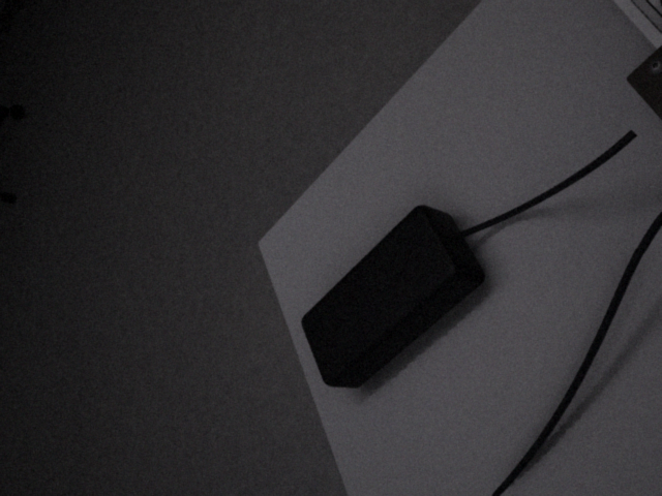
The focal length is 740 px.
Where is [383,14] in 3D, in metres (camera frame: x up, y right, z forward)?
(0.489, 0.109, 1.555)

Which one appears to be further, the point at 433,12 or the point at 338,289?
the point at 433,12

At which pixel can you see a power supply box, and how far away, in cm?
[415, 269], 45.5 cm

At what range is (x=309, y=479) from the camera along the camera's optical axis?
1469 mm

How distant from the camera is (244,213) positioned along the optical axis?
70.28 inches

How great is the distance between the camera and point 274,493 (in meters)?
1.536

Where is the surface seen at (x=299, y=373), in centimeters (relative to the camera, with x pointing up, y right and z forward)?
(-26.2, -6.6, 154.6)

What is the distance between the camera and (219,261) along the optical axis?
5.984ft

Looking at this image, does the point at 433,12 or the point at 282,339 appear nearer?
the point at 433,12

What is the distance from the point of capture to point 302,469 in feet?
4.885

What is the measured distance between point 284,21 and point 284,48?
0.073m

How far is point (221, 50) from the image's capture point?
78.38 inches

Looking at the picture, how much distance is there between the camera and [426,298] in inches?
17.57

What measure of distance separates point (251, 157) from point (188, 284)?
14.68 inches

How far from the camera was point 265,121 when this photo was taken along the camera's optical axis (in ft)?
5.875

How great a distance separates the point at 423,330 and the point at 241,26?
162.4 centimetres

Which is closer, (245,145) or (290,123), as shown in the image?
(290,123)

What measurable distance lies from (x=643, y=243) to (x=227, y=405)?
1452mm
